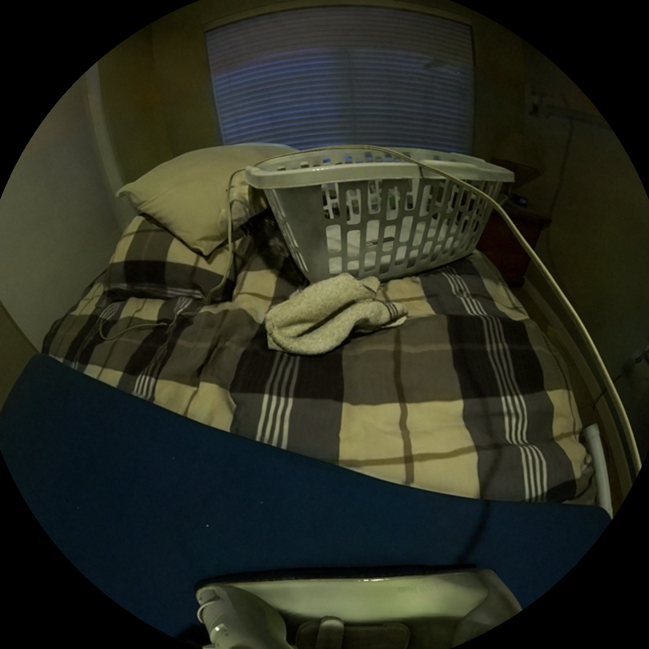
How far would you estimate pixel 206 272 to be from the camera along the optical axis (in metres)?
0.451

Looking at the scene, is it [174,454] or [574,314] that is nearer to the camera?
[574,314]

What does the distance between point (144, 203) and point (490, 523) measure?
2.848ft

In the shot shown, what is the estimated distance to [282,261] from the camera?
537 mm

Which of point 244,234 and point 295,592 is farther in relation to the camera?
point 244,234

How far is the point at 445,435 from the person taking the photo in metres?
0.232

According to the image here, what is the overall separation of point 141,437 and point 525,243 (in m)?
0.460

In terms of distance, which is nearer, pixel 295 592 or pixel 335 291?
pixel 295 592

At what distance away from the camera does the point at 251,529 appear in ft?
0.509

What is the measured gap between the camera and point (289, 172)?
25.7 centimetres

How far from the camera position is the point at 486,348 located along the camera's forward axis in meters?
0.288

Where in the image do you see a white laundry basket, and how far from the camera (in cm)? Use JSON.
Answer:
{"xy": [373, 236], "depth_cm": 63.4}

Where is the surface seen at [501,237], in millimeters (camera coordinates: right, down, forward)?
(1143, -561, 1179)

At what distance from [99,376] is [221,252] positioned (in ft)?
1.273

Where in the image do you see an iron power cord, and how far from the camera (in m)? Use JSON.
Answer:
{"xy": [504, 214], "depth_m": 0.174}

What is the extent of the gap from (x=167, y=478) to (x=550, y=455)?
45.0 cm

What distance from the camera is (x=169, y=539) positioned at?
133 mm

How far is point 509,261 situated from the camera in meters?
1.296

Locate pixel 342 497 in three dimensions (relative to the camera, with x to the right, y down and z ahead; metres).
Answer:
(0.016, 0.158, 0.179)
